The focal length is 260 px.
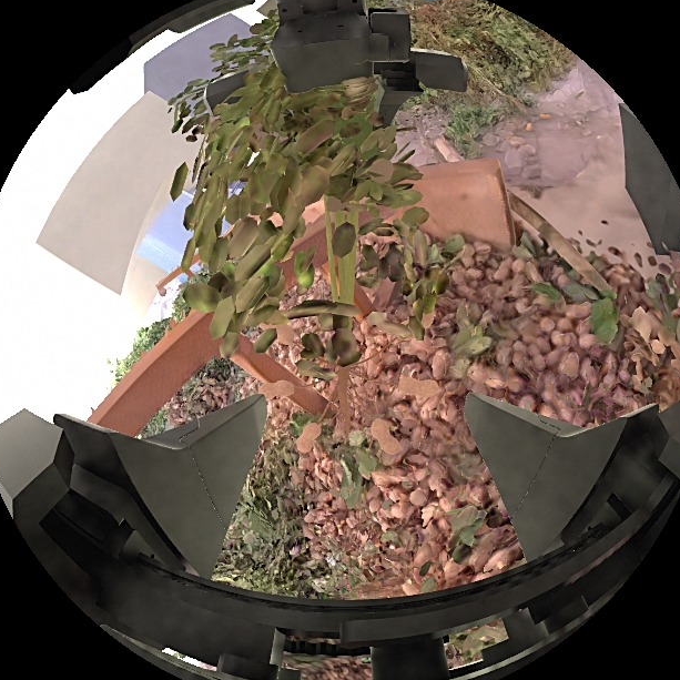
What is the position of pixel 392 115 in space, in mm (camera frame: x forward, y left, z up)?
(142, -40, 173)

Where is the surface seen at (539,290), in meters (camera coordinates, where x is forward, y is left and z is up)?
(0.200, -0.200, 0.051)

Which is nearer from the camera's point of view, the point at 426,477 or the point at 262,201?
the point at 262,201

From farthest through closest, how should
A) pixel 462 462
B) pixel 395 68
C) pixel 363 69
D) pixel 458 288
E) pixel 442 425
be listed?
1. pixel 458 288
2. pixel 442 425
3. pixel 462 462
4. pixel 395 68
5. pixel 363 69

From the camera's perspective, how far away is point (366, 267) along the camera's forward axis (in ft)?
0.58

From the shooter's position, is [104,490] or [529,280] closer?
[104,490]

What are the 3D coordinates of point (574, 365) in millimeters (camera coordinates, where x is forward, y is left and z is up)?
(156, -202, -21)

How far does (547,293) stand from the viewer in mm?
190

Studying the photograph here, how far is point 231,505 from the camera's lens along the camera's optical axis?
0.07m

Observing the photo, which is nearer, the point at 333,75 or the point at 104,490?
the point at 104,490

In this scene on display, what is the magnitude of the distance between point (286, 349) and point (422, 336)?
0.34 metres

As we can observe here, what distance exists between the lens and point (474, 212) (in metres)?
0.26

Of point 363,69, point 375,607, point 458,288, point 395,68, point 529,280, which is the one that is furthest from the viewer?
point 458,288

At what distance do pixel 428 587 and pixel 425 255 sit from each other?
0.565 ft

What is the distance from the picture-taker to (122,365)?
1157mm

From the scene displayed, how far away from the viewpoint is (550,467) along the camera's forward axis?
49 millimetres

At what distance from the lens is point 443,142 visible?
0.41 metres

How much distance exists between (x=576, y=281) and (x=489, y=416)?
0.24 metres

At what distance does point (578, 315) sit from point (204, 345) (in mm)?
351

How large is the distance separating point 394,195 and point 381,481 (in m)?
0.22

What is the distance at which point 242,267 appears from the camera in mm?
71

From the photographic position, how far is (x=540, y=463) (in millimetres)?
53

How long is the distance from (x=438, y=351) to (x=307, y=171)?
20.9 cm
